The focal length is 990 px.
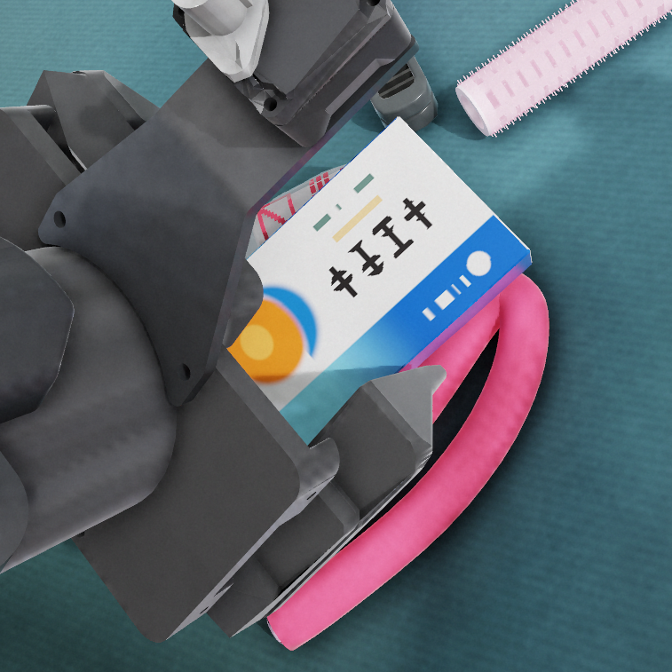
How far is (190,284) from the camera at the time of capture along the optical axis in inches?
6.92

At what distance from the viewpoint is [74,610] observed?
32.1 centimetres

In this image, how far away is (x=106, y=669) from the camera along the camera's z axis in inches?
12.09

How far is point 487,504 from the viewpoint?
0.938ft

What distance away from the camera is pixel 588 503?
0.275m

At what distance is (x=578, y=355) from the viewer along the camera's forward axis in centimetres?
29.7

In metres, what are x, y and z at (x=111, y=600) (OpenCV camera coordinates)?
(-0.072, 0.085, 0.318)

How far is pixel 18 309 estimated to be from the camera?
16.0cm

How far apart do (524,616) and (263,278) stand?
12.1 cm

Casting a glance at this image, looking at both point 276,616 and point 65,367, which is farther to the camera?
point 276,616

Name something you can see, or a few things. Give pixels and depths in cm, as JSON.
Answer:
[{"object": "light pink hair roller", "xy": [509, 85], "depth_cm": 33.0}, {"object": "hot pink foam curler rod", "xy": [508, 416], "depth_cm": 28.1}]

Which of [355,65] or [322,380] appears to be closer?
[355,65]

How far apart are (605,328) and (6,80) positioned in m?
0.321

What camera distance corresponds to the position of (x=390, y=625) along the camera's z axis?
0.919 feet

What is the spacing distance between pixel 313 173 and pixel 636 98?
0.385 ft

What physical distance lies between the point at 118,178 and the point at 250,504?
0.065m

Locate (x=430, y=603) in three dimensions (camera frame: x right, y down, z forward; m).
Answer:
(0.027, 0.075, 0.279)

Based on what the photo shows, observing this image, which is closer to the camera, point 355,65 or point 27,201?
point 355,65
